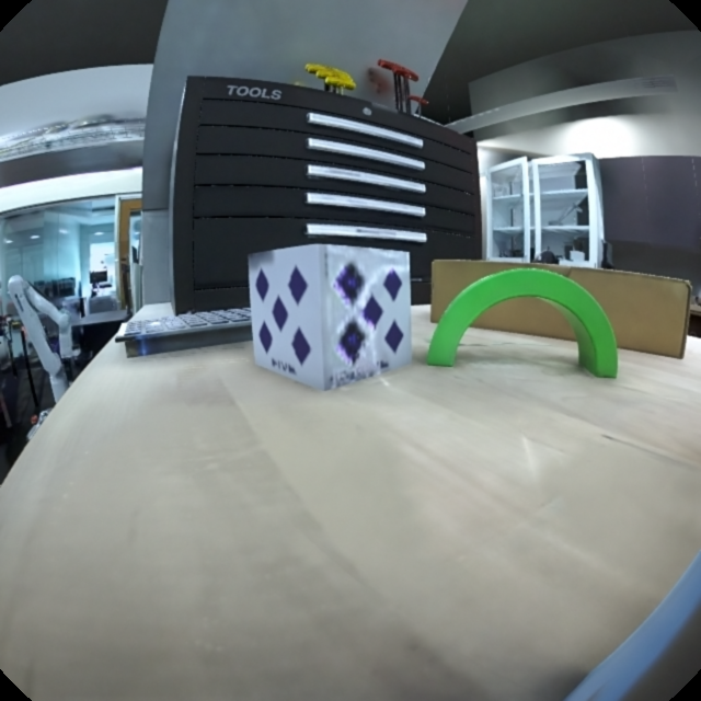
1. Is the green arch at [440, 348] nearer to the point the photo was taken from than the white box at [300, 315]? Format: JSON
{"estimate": false}
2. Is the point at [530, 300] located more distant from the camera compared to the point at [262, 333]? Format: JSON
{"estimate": true}
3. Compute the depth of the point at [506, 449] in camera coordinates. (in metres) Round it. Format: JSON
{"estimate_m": 0.11}
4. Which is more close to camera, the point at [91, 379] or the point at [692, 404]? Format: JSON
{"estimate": "point at [692, 404]"}
